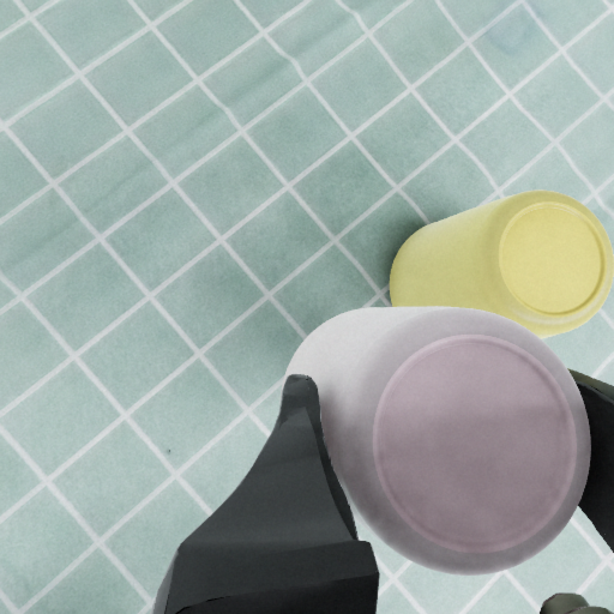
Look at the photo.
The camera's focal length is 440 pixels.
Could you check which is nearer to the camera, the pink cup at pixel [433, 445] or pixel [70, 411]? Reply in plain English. That's the pink cup at pixel [433, 445].
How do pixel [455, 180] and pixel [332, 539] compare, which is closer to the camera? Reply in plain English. Pretty sure it's pixel [332, 539].
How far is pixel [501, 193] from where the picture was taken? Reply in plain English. That's 0.259 m.
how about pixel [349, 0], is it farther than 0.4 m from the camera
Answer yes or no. no
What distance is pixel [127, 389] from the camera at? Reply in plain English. 0.225 m from the camera.
